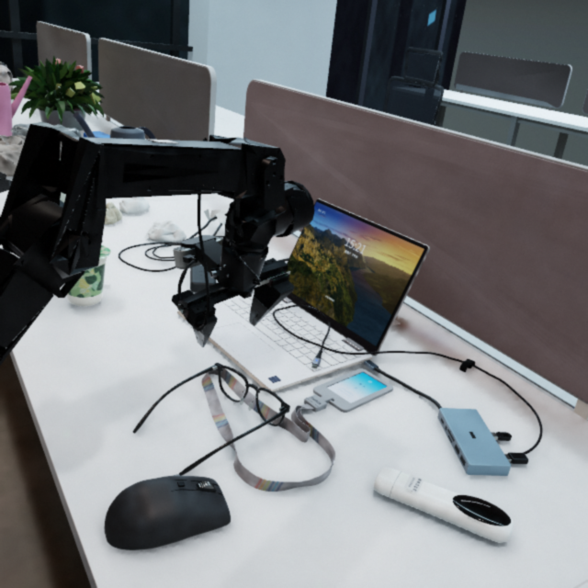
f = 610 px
Query: Range to the black charging cable at x=469, y=363? Use a full sentence.
Result: The black charging cable at x=469, y=363 lies at roughly 1020 millimeters from the camera.
Query: closer to camera: the black eyeglasses at x=264, y=398 or the tissue ball at x=175, y=233? Use a full sentence.
Result: Of the tissue ball at x=175, y=233 and the black eyeglasses at x=264, y=398, the one nearer the lens is the black eyeglasses.
Query: How far back from the lens is the grey lanyard at x=334, y=394? Use a full sentence.
Result: Measured from the camera, the grey lanyard at x=334, y=394 is 903 millimeters away.
Query: Depth estimate for the spot at pixel x=468, y=310, please. Use a full sentence.
Result: The spot at pixel x=468, y=310 appears at a camera distance of 1089 millimeters.
Query: Is the blue-grey hub at x=462, y=425 in excess of 1000 millimeters from the lens?
Result: nope
Query: Camera-to-spot at pixel x=346, y=197 range? Use a full sentence.
Result: The spot at pixel x=346, y=197 lies at roughly 1351 millimeters from the camera.
Query: Distance between the black eyeglasses at x=264, y=398 and the grey lanyard at x=334, y=394 please
Use a full sentence.
Result: The distance from the black eyeglasses at x=264, y=398 to the grey lanyard at x=334, y=394 is 128 millimeters.
